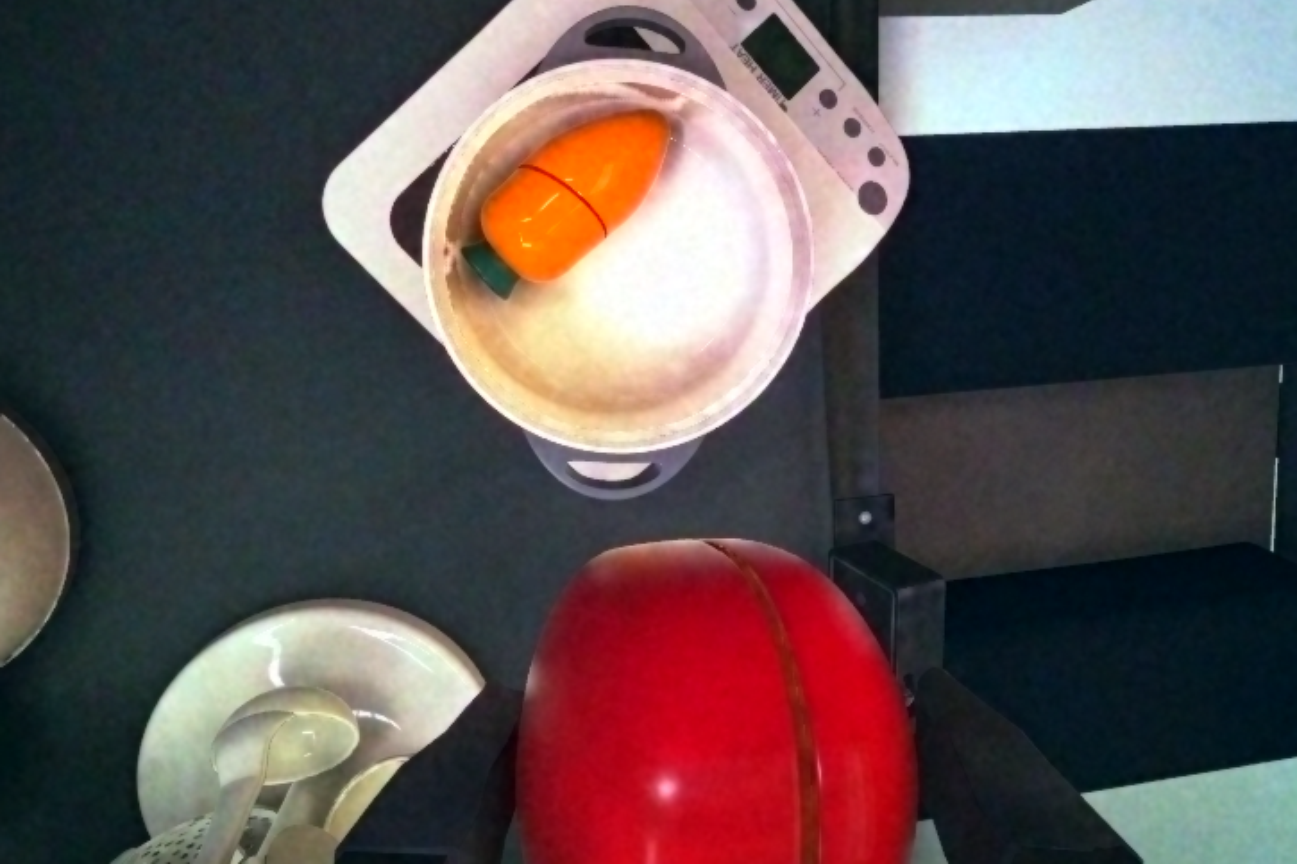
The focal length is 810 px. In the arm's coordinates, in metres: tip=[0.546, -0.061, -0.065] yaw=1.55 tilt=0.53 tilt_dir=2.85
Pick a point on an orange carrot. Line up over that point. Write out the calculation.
Orange carrot: pixel (535, 226)
Where the gripper would land: (690, 609)
Gap right in the image: about -0.028 m
Gap up in the image: about 0.067 m
Image right, in the arm's axes = (cos(yaw), sin(yaw)) = (cos(1.55), sin(1.55)) = (0.021, 1.000)
Image up, in the arm's axes = (-sin(yaw), cos(yaw)) = (-1.000, 0.021)
Move = gap right * image right + gap up * image up = -0.028 * (0.021, 1.000) + 0.067 * (-1.000, 0.021) = (-0.068, -0.027) m
Target = tip + move = (0.546, -0.061) + (-0.068, -0.027) = (0.478, -0.088) m
Length of the move = sqrt((-0.068)^2 + (-0.027)^2) = 0.073 m
Lined up before the move (within 0.02 m)? 0.073 >= 0.02, so no
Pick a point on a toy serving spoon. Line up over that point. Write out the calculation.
Toy serving spoon: pixel (319, 741)
Where the gripper would land: (690, 609)
Gap right in the image: about -0.115 m
Gap up in the image: about -0.128 m
Image right, in the arm's axes = (cos(yaw), sin(yaw)) = (cos(1.55), sin(1.55)) = (0.021, 1.000)
Image up, in the arm's axes = (-sin(yaw), cos(yaw)) = (-1.000, 0.021)
Move = gap right * image right + gap up * image up = -0.115 * (0.021, 1.000) + (-0.128) * (-1.000, 0.021) = (0.126, -0.118) m
Target = tip + move = (0.546, -0.061) + (0.126, -0.118) = (0.672, -0.179) m
Length of the move = sqrt(0.126^2 + (-0.118)^2) = 0.173 m
Lined up before the move (within 0.02 m)? 0.173 >= 0.02, so no
